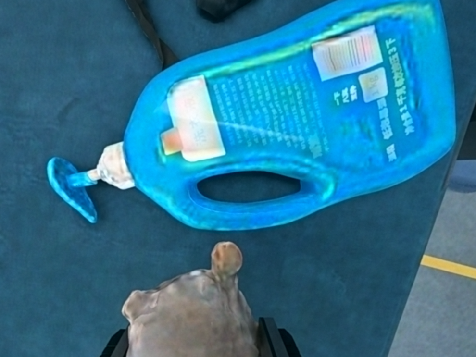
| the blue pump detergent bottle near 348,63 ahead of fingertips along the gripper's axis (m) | 0.043 |
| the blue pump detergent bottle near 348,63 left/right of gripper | right |
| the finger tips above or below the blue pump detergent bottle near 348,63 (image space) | below |
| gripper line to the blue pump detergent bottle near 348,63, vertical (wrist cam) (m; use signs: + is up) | 0.152 |
